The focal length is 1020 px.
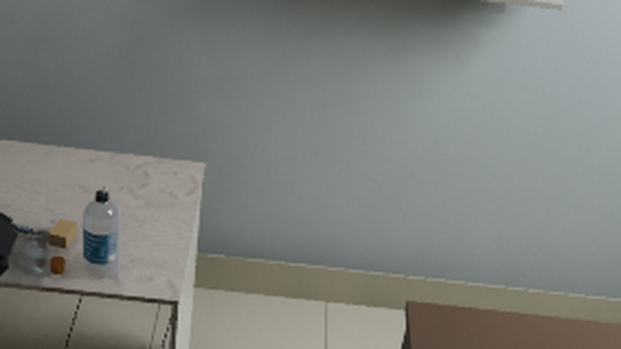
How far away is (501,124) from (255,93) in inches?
30.15

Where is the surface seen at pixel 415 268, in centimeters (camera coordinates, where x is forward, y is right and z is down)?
(349.4, 36.0, 32.3)

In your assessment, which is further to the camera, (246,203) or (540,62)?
(246,203)

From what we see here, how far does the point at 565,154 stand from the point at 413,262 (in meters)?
0.627

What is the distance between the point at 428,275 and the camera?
3.509 m

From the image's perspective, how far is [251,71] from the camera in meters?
3.095

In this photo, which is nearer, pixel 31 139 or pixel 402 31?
pixel 402 31

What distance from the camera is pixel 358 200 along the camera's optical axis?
3.345 metres

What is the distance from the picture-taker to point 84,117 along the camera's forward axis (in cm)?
319.2

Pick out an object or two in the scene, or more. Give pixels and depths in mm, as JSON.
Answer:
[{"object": "clear bottle", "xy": [104, 253], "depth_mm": 2348}]

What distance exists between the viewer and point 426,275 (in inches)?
138.14

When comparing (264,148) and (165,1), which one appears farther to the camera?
(264,148)

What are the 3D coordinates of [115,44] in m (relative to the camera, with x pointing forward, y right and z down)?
(3.055, -0.582, -0.385)

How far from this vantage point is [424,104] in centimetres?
314.7

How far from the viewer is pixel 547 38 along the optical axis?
3.021m

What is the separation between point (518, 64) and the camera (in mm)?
3069

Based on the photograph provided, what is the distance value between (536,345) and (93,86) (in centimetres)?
172.3

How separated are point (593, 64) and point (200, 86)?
1.181 metres
